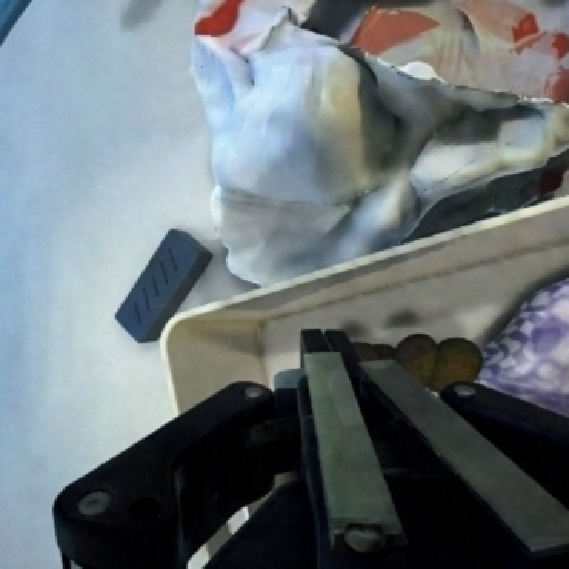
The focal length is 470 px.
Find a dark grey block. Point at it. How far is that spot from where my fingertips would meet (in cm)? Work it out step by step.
Where the fingertips would meet: pixel (321, 355), depth ≈ 16.9 cm
Dark grey block: pixel (185, 251), depth ≈ 49.7 cm
Forward = object depth − fingertip depth = 49.7 − 16.9 = 32.8 cm
Right of the fingertips ≈ -7.3 cm
Down from the fingertips ≈ -5.3 cm
Distance = √(forward² + right² + down²) = √(32.8² + (-7.3)² + (-5.3)²) = 34.0 cm
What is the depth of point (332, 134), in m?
0.245
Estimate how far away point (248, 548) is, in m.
0.078
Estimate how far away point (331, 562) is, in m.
0.067
